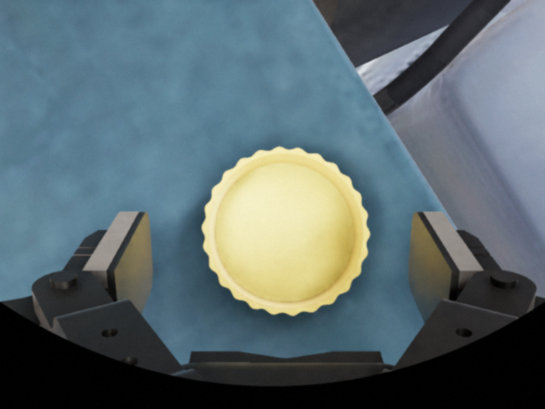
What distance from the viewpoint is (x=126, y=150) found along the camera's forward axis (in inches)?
7.80

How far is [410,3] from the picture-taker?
443 millimetres

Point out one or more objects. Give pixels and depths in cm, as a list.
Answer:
- round yellow container (265, 255): 19.4 cm

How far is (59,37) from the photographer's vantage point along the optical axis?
0.658 ft

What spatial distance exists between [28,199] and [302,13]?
0.331 ft

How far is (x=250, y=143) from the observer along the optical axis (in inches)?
7.82

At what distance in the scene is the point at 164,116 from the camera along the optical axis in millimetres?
199

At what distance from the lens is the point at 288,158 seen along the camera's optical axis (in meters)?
0.190

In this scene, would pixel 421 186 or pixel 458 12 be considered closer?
pixel 421 186

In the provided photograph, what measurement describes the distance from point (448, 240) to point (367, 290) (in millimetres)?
53

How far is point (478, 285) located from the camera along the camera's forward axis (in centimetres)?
12.5

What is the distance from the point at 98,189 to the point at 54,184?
13 millimetres

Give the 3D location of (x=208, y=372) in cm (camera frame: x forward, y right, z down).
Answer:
(10.0, -1.0, 2.6)

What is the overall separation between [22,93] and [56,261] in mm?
52

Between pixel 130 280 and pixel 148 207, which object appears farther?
pixel 148 207

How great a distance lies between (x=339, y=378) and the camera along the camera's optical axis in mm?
99

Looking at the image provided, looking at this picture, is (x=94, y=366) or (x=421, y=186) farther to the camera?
(x=421, y=186)

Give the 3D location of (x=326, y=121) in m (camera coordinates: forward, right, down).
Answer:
(0.200, 0.017, -0.025)
